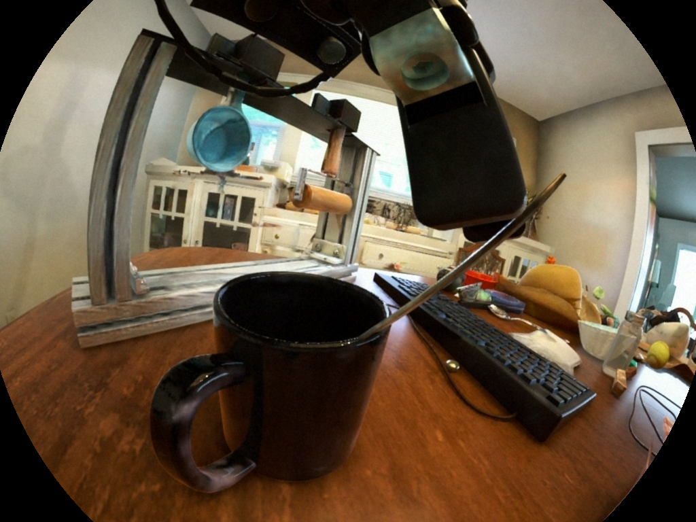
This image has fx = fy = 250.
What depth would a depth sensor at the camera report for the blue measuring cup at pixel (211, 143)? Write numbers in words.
Twenty-three centimetres.
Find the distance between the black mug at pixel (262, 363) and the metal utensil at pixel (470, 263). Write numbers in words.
Seven centimetres.
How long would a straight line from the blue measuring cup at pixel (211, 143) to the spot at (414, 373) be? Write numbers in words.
Thirty-three centimetres.
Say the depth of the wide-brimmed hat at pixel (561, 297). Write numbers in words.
Forty-three centimetres.
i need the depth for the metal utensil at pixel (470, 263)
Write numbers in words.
Six centimetres.
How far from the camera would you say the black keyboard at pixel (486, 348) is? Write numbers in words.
Twenty-three centimetres.
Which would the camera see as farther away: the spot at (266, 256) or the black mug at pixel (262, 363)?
The spot at (266, 256).
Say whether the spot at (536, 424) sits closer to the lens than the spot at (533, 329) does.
Yep.
